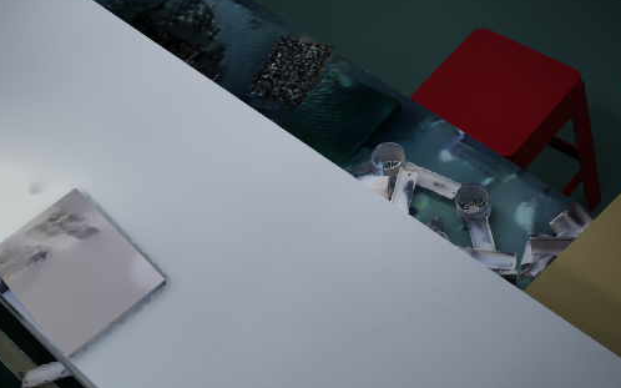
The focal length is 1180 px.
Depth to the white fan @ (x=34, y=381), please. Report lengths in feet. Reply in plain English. The camera is 6.3 feet from the white fan @ (x=34, y=381).
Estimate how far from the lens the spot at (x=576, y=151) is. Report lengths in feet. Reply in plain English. 8.9 feet, roughly.
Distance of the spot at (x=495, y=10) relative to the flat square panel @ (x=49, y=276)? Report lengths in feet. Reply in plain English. About 6.8 feet.
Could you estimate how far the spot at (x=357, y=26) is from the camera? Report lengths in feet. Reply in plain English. About 10.9 feet from the camera.
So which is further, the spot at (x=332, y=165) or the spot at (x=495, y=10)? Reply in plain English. That's the spot at (x=495, y=10).
